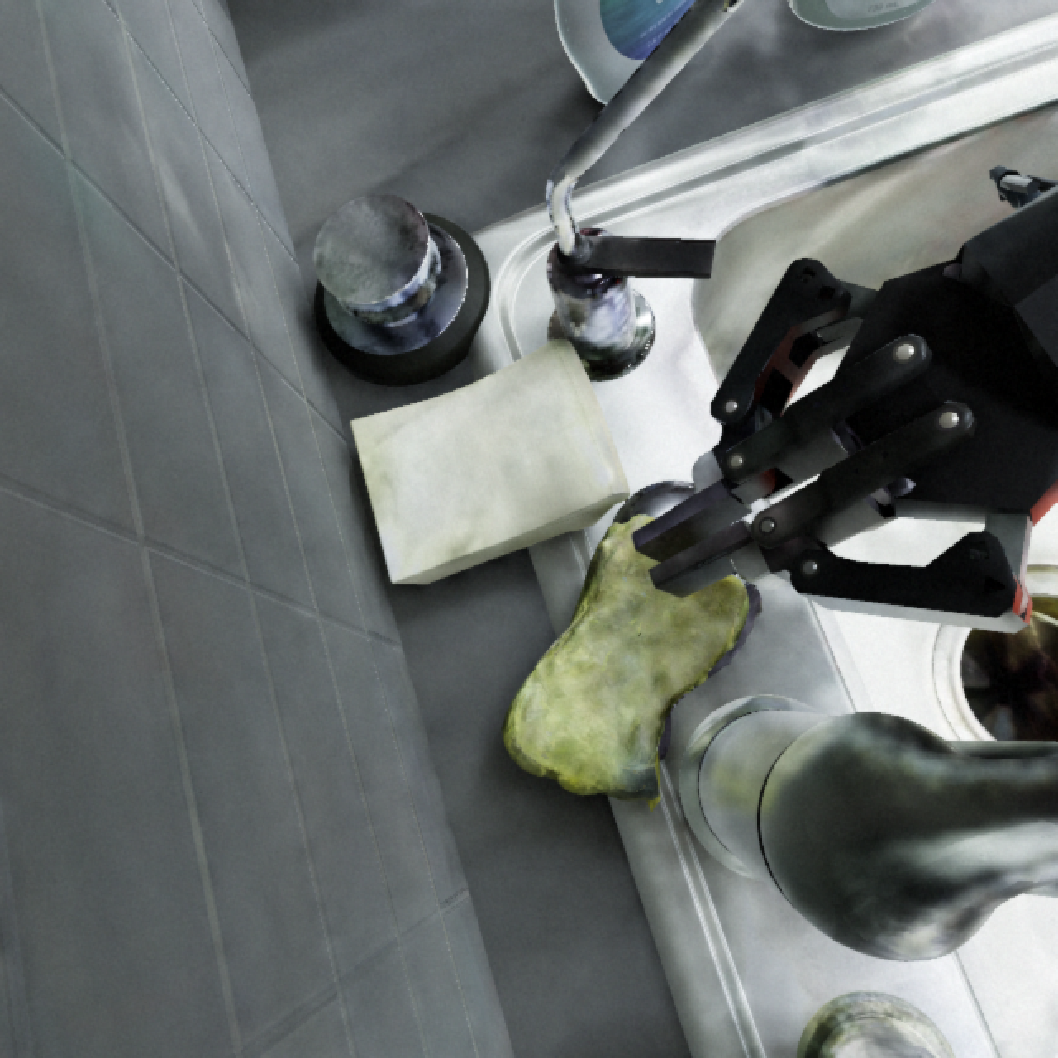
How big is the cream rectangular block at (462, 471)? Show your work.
True size ≈ 10.0 cm
Edge pixels: (371, 504), (606, 420)
Size in pixels = √((606 - 371)² + (504 - 420)²) = 250 px
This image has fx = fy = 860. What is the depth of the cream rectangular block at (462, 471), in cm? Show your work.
Depth = focal length · true size / size in pixels = 860 · 10.0 / 250 = 34.4 cm
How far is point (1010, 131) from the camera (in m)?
0.387
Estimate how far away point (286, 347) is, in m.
0.338
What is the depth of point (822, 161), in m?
0.384
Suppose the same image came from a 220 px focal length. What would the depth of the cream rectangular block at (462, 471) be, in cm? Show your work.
Depth = focal length · true size / size in pixels = 220 · 10.0 / 250 = 8.8 cm
